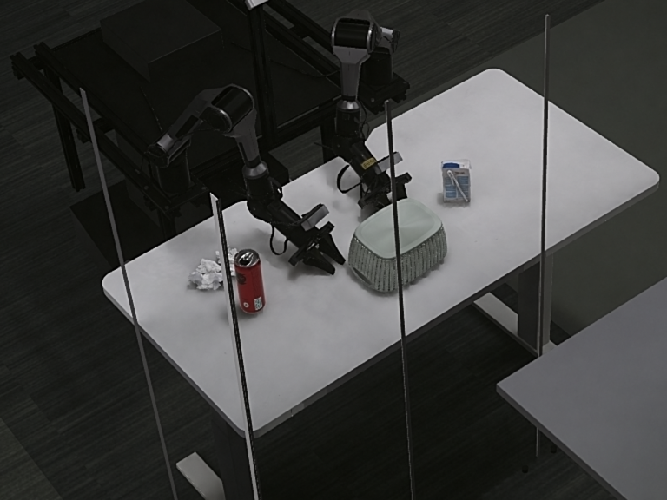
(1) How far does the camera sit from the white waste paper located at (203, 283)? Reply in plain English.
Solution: Depth: 11ft.
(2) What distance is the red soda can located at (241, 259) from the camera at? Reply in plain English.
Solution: Around 11ft.
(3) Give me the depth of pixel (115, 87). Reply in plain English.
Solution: I'd say 13ft.
